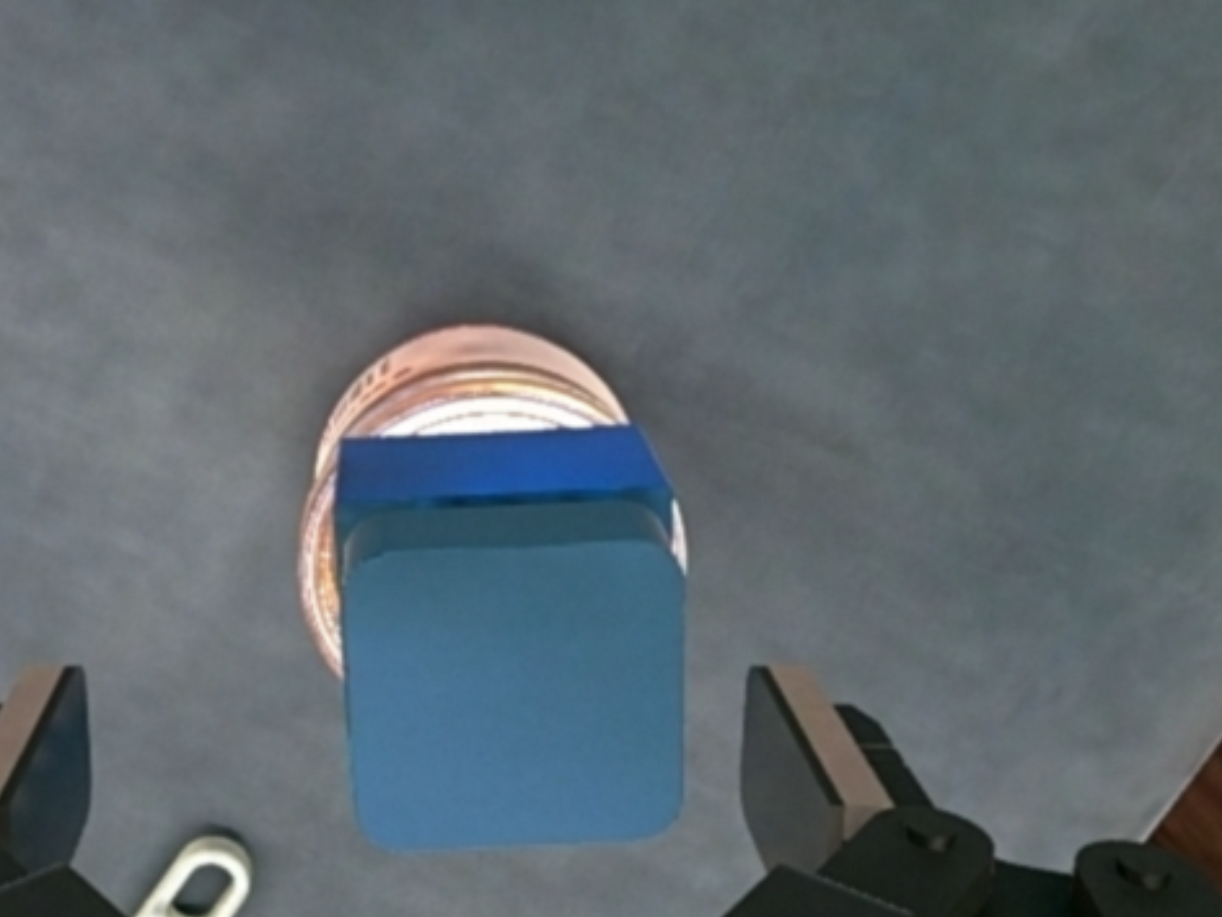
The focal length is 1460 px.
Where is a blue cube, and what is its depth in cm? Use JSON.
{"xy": [498, 651], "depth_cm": 25.2}
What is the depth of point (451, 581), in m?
0.25
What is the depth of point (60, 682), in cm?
17.9
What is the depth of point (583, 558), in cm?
24.7
